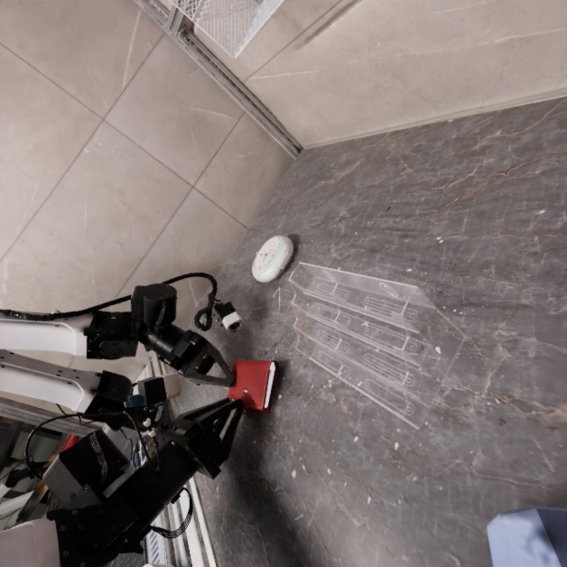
[INFO] 3D distance between the clear acrylic rack seen at (349, 348) and the red card holder seen at (255, 399): 19.4 cm.
[INFO] viewer distance to the clear acrylic rack seen at (349, 348): 39.4 cm.
[INFO] the red card holder seen at (255, 399) observed depth: 51.3 cm.
[INFO] farther from camera (the spot at pixel (162, 256) vs the spot at pixel (463, 331)): The spot at pixel (162, 256).
